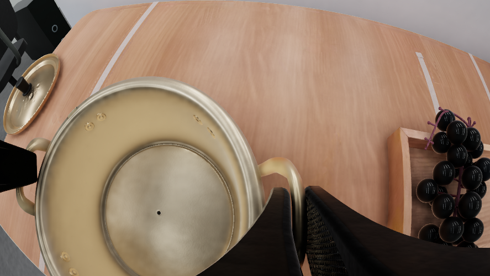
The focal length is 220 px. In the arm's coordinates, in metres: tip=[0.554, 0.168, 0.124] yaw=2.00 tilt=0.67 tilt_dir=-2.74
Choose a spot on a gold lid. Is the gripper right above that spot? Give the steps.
Gold lid: pixel (40, 87)
Where the gripper would land: (277, 218)
Offset right in the image ≈ -0.383 m
Offset up in the image ≈ 0.139 m
Image right, in the arm's axes = (cos(yaw), sin(yaw)) = (cos(2.00), sin(2.00)) = (-0.416, 0.909)
Image up, in the arm's axes = (-sin(yaw), cos(yaw)) = (-0.909, -0.416)
Move = offset right × image right + offset up × image up = -0.383 × (-0.416, 0.909) + 0.139 × (-0.909, -0.416) = (0.033, -0.406) m
Goal = tip + move = (0.554, 0.168) + (0.033, -0.406) = (0.587, -0.238) m
Length of the move = √(0.033² + (-0.406)²) = 0.407 m
Lined up (within 0.02 m)? 0.407 ≥ 0.02, so no
